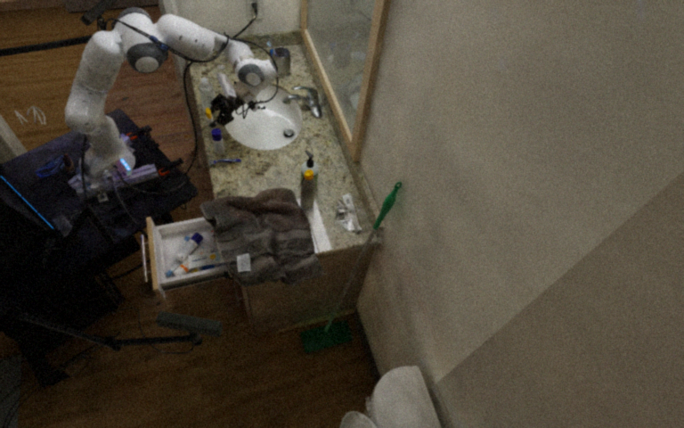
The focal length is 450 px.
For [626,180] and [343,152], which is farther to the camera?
[343,152]

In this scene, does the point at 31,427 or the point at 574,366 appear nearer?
the point at 574,366

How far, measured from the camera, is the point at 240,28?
212.0 cm

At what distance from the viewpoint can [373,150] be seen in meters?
1.593

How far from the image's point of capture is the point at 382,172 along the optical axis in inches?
61.11

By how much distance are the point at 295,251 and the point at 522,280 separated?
0.878 m

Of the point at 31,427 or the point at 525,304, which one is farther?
the point at 31,427

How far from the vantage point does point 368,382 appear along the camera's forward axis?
7.247 feet

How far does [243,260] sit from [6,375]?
1.420 metres

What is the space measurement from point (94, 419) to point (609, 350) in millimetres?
2113

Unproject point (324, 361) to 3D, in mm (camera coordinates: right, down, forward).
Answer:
(-86, 734, 2244)

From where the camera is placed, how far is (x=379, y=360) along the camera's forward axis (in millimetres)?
2080

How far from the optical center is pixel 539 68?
74.6 centimetres

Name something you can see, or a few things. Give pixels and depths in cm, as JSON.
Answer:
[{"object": "drawer", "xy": [159, 240], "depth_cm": 169.0}, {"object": "mop", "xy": [336, 333], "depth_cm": 230.7}, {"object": "towel", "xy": [248, 241], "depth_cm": 157.7}]

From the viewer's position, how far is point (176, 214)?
8.596ft

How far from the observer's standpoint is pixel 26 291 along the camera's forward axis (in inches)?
61.84

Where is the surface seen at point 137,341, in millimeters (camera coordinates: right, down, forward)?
(-583, 364, 1285)

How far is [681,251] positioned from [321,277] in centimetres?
143.2
